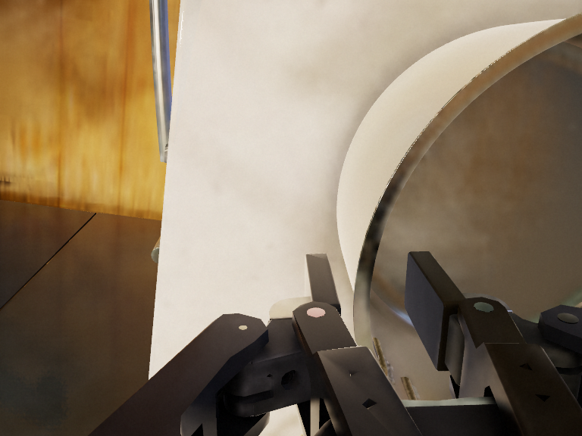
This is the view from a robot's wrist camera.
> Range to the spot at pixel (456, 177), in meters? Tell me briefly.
The range from the camera to the spot at pixel (456, 177) is 0.243 meters.
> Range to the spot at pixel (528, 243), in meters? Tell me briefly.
The range from the camera to the spot at pixel (528, 243) is 0.255 meters.
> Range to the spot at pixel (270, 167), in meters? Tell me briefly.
The range from the camera to the spot at pixel (270, 167) is 0.243 meters.
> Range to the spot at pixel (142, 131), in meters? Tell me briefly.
The range from the camera to the spot at pixel (142, 131) is 1.137 meters.
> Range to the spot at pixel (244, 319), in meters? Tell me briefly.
The range from the camera to the spot at pixel (244, 319) is 0.121 meters.
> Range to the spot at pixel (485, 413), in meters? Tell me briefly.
The range from the camera to the spot at pixel (485, 413) is 0.094 meters.
